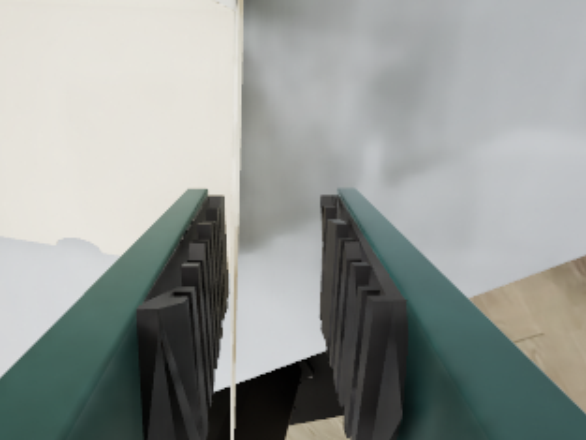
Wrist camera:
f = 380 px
The point at x=165, y=15 is how far from the camera, in mm?
110
What's the camera's distance to the point at x=339, y=236, in mm?
57
Where along the depth axis is the point at x=399, y=306, counting from the camera, in mm?
37
Taking the point at x=433, y=306 as the reference, how far behind it is the point at x=571, y=345 in depth, in mm?
1011
What's the camera's distance to the point at x=167, y=176, in mm?
125
depth from camera for the point at x=118, y=263
(Unit: mm)
44
